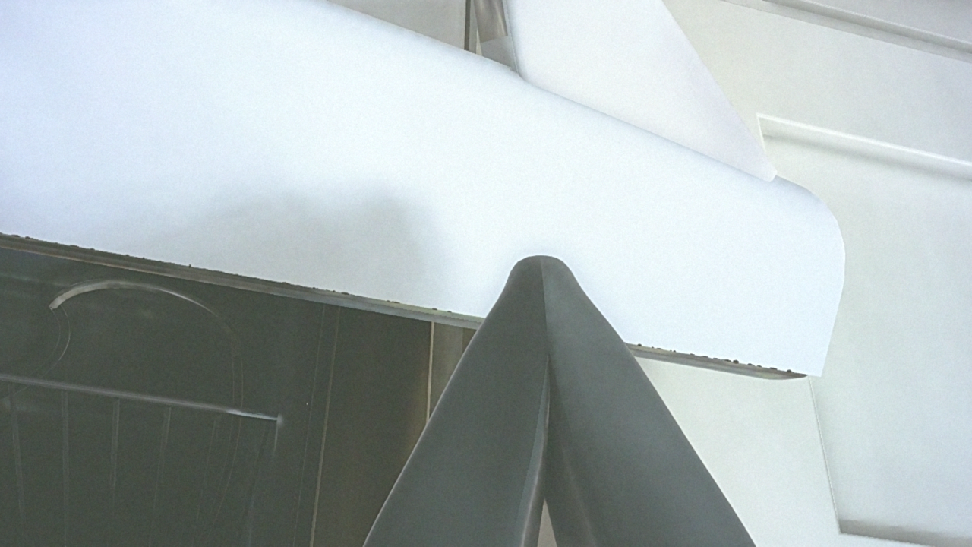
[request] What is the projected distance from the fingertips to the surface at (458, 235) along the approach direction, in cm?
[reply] roughly 2.8 cm
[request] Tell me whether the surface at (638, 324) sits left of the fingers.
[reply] no
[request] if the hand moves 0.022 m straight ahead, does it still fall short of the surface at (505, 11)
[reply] yes
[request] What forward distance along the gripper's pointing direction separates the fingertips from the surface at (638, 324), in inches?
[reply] roughly 1.0 in
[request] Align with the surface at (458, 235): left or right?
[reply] left
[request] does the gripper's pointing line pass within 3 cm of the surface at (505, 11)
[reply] yes
